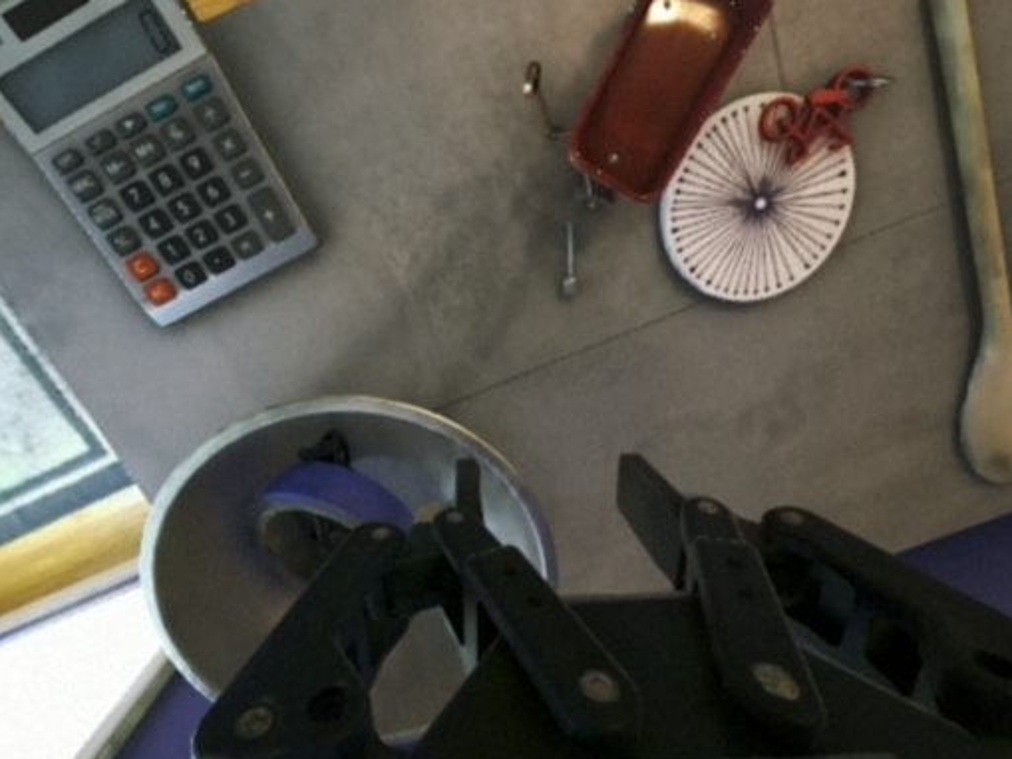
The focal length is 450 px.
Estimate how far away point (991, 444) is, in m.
0.295
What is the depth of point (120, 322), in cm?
25.3
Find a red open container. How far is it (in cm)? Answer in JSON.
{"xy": [663, 84], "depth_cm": 21.0}
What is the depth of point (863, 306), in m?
0.270
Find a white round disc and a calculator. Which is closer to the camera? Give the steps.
White round disc: pixel (756, 251), depth: about 25.1 cm
Calculator: pixel (158, 112), depth: about 21.1 cm
Depths: 21.1 < 25.1
Answer: calculator
